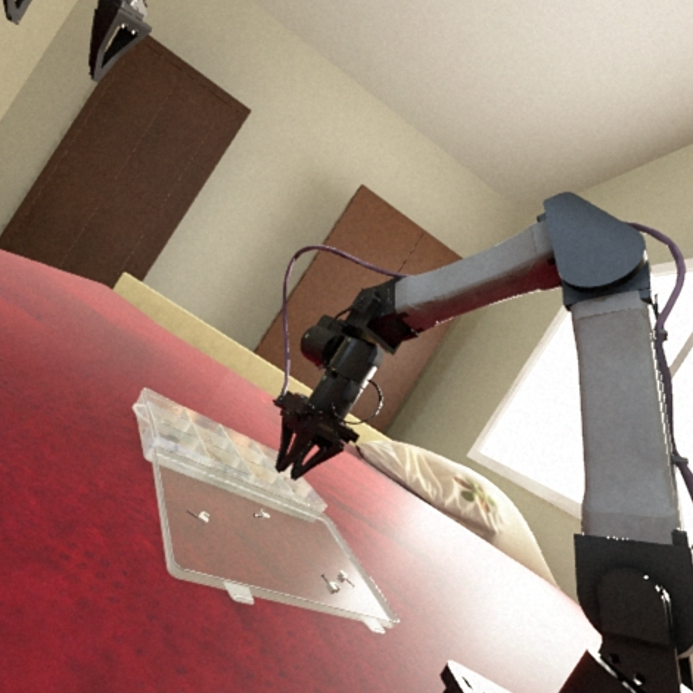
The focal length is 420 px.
Operator: Need depth of the clear organizer box at (249, 544) from the camera. Use millimetres.
Robot: 342 mm
Operator: What distance separates the point at (280, 627) from the camera, in millimetres?
Robot: 273 mm
Operator: What's the camera's distance to the point at (103, 36), in millimetres?
Robot: 405 mm
Operator: What is the distance between the camera and the point at (34, 345), in millimetres?
Robot: 485 mm
Operator: Please estimate how far the clear organizer box at (249, 544) lies from the point at (280, 627). Use millimetres.
Robot: 82 mm
Operator: The point at (103, 36) and the point at (621, 661): distance, in millimetres?
Robot: 653 mm
Operator: How far does the point at (145, 528) lie from the point of view of this shot, in millimetres?
Robot: 279 mm
